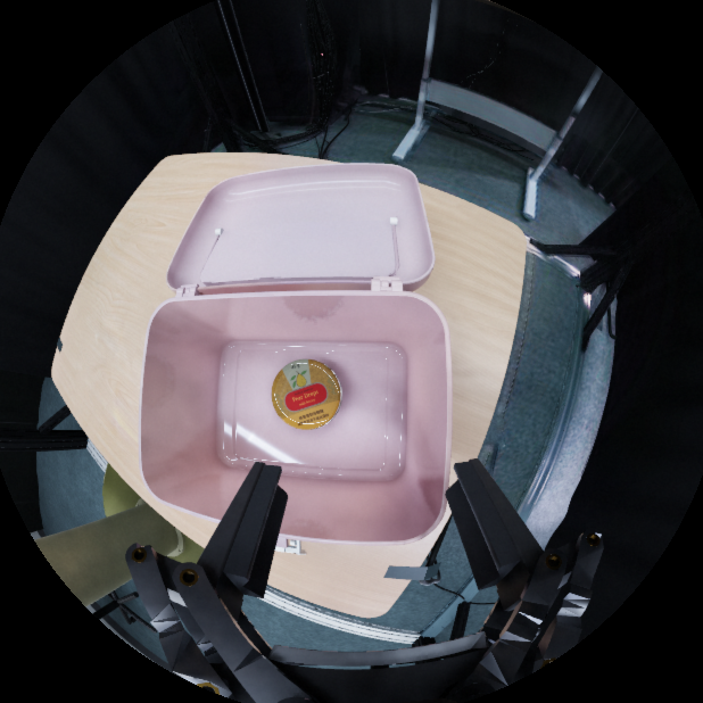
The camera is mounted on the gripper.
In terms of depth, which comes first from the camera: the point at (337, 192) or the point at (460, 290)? point at (337, 192)
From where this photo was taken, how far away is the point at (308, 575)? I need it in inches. 8.9
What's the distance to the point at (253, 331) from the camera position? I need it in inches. 9.4
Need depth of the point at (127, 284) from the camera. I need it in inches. 12.3
